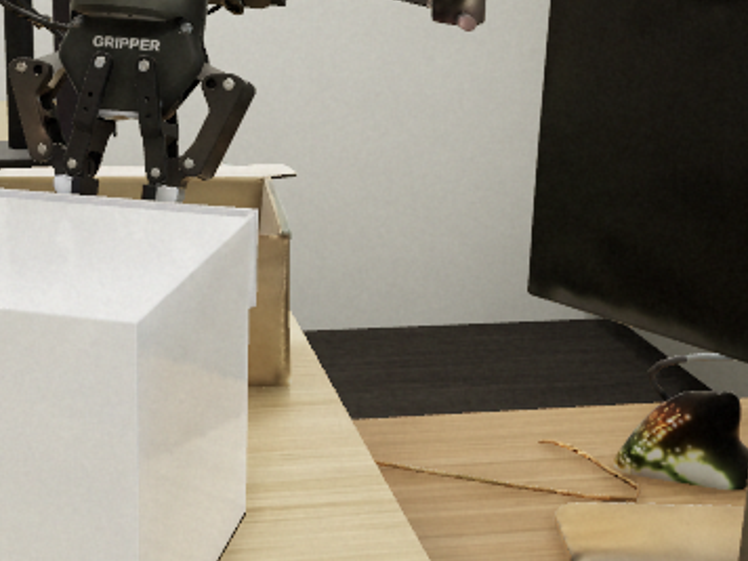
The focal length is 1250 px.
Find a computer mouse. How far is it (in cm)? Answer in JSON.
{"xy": [700, 419], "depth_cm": 89.9}
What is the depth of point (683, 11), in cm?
70.1
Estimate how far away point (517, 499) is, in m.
0.88
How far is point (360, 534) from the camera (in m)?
0.65
